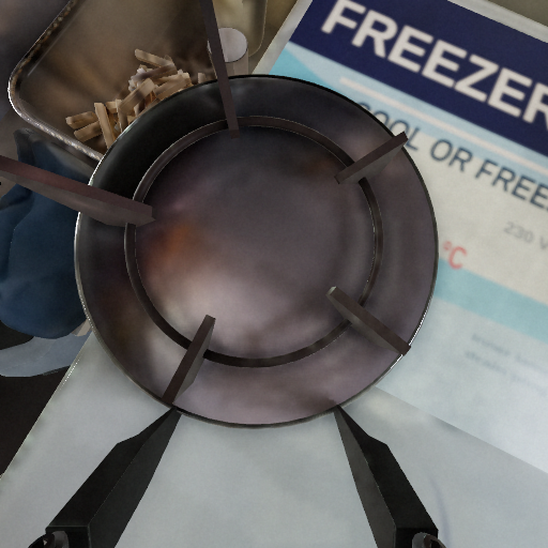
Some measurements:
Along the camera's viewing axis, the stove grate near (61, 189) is 77 mm out.
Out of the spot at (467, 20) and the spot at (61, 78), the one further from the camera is the spot at (61, 78).
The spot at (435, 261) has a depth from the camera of 122 mm.
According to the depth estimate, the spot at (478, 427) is 121 mm from the camera.
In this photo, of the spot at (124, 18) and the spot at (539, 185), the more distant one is the spot at (124, 18).
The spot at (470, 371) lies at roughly 124 mm from the camera.
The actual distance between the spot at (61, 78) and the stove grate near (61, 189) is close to 238 mm.
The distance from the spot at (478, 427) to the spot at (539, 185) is 170 mm.
